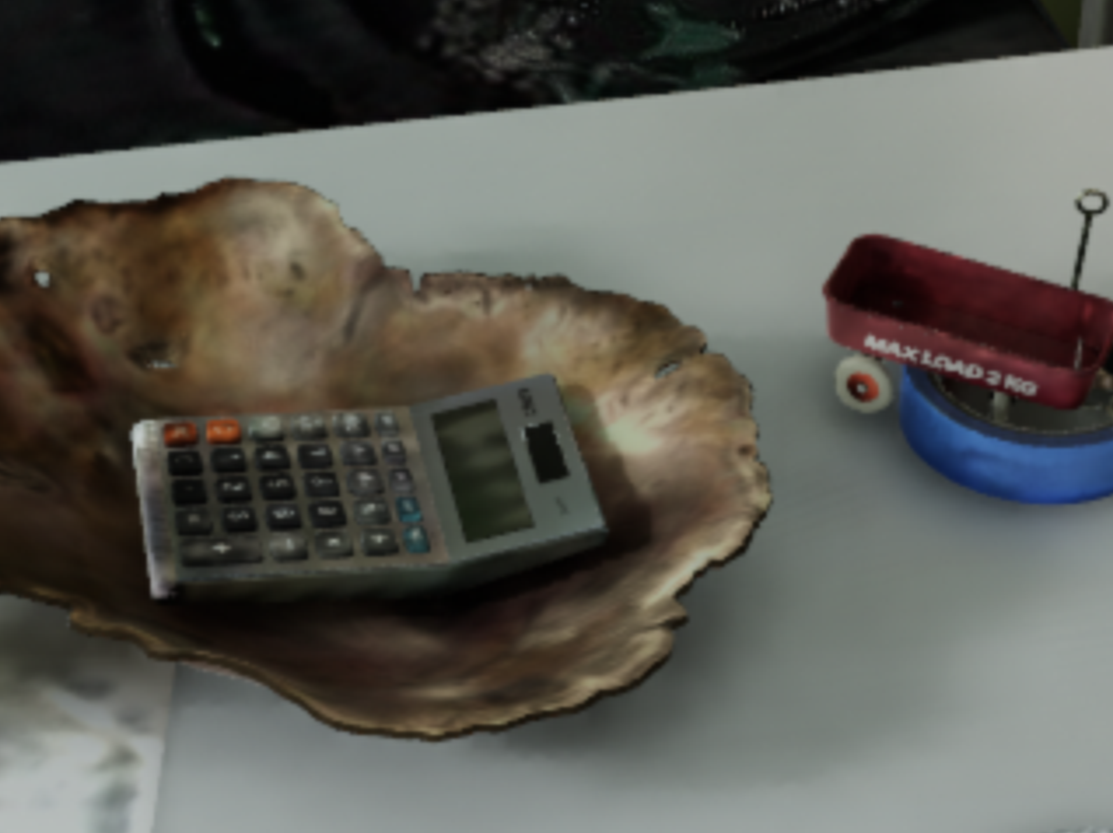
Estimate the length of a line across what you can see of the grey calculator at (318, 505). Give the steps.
True size ~ 14.1 cm
Edges: (143, 526), (587, 474)
Apparent size = sqrt((587 - 143)**2 + (526 - 474)**2) = 447 px
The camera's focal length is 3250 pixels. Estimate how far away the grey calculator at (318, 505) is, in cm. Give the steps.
Distance = focal length * true size / apparent size = 3250 * 14.1 / 447 = 102.5 cm
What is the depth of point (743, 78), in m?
1.717
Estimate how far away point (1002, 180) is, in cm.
126.9
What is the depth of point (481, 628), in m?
1.017
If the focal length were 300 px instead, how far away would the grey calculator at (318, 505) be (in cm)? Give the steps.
Distance = focal length * true size / apparent size = 300 * 14.1 / 447 = 9.5 cm
